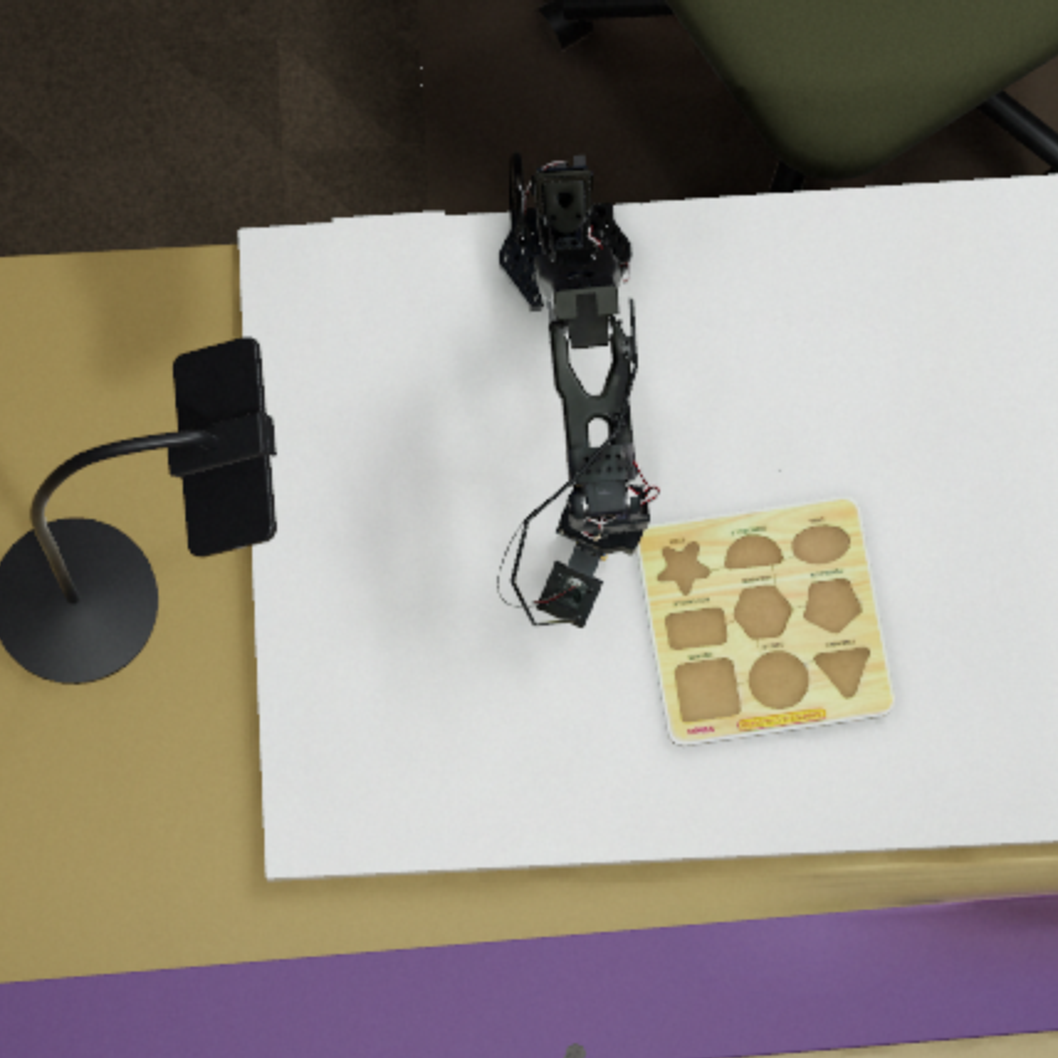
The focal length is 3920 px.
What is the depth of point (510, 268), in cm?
327.0
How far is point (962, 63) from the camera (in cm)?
360.4
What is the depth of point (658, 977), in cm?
316.9
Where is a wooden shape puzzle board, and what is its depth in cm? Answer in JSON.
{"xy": [782, 592], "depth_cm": 321.1}
